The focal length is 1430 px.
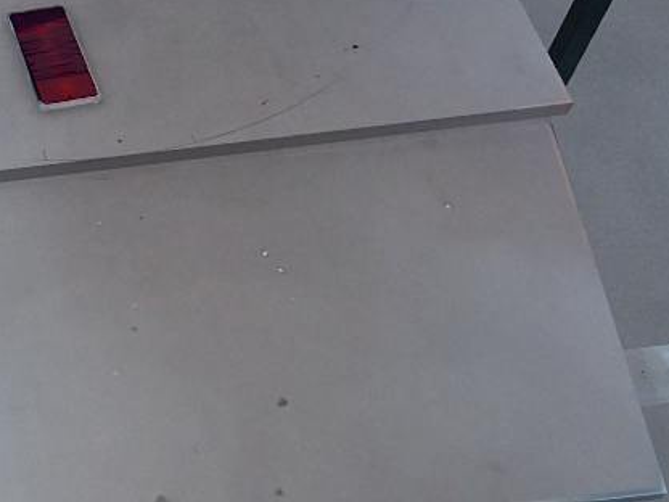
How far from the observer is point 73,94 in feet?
6.10

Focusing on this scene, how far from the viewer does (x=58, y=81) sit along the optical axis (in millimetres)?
1865

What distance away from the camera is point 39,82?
73.08 inches

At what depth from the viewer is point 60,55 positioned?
6.203 ft

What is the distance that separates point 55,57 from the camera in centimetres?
188.7

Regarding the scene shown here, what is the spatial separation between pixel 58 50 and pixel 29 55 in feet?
0.13

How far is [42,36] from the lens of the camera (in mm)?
1903

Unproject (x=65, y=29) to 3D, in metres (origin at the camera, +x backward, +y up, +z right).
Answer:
(-1.919, 0.298, -0.362)

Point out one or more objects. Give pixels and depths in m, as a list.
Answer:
- smartphone [53,42]: 1.901 m

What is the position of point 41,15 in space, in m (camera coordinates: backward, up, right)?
(-1.924, 0.318, -0.396)

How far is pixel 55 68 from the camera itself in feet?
6.16

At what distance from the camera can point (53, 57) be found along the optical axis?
1.89m

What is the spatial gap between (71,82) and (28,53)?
73 mm
